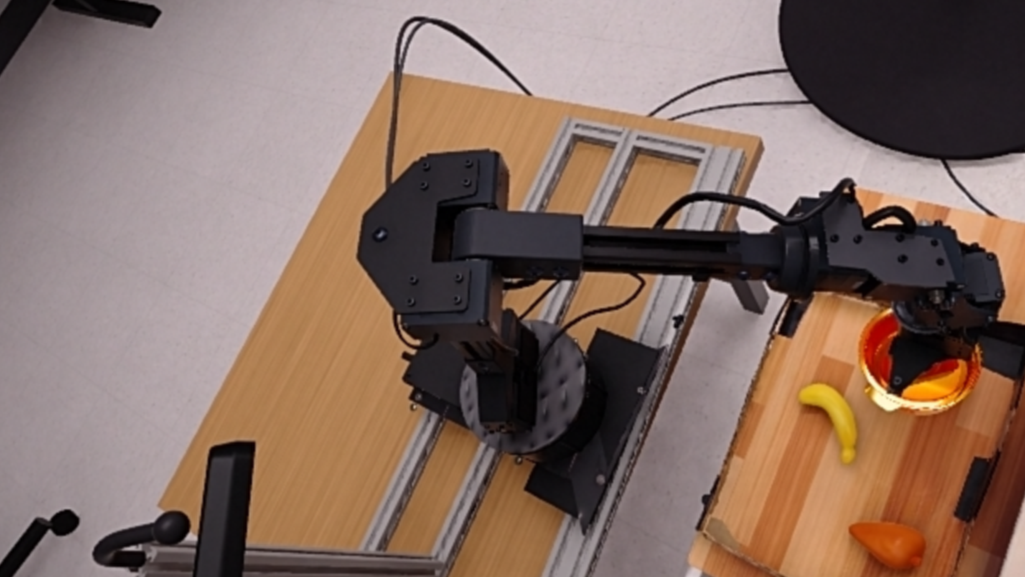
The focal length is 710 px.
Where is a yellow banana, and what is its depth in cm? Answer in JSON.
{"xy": [846, 432], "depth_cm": 60.9}
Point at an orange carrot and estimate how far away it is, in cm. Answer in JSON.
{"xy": [905, 541], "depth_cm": 54.8}
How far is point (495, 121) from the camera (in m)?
0.93
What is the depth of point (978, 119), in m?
1.18
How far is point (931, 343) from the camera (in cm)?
47.1
